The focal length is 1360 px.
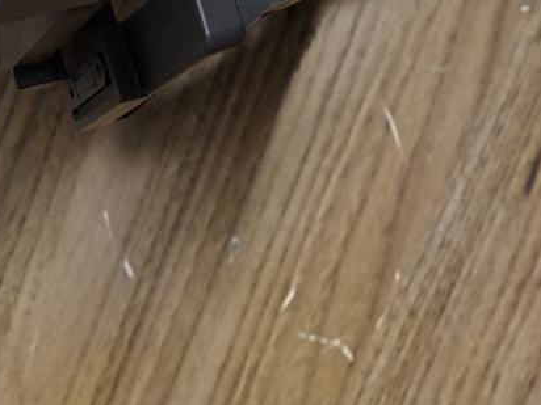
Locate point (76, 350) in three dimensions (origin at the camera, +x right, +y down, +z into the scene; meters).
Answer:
(-0.064, 0.049, 0.443)

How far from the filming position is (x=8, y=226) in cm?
44.5

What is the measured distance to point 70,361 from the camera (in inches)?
17.45

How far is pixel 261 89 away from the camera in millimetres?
445

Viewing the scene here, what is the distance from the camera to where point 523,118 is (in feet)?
1.457

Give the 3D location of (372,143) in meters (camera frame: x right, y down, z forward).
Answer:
(0.033, -0.019, 0.444)

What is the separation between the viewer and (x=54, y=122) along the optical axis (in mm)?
445

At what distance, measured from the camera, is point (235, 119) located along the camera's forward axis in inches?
17.52

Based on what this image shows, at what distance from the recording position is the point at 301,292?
0.443 meters

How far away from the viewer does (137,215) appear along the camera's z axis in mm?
444

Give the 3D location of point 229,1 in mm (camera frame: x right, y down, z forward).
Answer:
(-10, -46, 313)

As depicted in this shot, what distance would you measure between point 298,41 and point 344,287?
0.081m

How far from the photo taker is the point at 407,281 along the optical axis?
443 mm
